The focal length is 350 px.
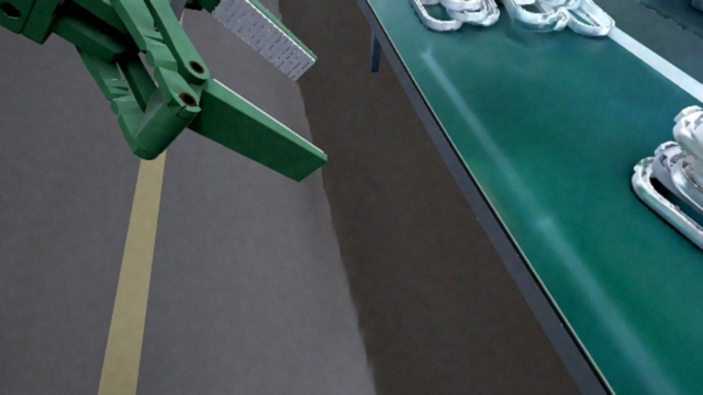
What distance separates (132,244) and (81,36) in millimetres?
1200

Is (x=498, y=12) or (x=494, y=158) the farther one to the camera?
(x=498, y=12)

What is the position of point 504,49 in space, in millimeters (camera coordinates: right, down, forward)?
(220, -212, 505)

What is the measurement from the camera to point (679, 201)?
0.333 metres

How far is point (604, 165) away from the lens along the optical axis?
14.22 inches

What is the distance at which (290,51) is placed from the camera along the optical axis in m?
0.237

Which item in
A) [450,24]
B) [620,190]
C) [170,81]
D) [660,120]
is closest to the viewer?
[170,81]

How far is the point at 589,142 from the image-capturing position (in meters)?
0.383

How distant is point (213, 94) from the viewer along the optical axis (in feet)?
0.473

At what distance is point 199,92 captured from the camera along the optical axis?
0.138 m

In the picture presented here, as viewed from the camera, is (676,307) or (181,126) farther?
(676,307)

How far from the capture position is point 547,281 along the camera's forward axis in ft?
0.909

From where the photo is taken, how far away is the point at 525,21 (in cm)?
49.5

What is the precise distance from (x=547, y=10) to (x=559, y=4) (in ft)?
0.073

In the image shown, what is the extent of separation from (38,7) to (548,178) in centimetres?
38.0

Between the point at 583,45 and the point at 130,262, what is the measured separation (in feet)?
4.136

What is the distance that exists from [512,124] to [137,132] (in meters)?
0.378

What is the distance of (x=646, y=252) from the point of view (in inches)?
11.65

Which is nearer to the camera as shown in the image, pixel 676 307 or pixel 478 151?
pixel 676 307

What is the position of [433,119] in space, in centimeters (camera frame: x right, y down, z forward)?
(9.5, -9.1, 41.0)

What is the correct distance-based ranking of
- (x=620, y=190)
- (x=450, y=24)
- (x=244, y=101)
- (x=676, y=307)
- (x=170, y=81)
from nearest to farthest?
(x=170, y=81) < (x=244, y=101) < (x=676, y=307) < (x=620, y=190) < (x=450, y=24)

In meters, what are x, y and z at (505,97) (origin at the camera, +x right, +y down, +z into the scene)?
(0.189, -0.123, 0.432)

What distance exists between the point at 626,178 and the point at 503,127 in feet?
0.416
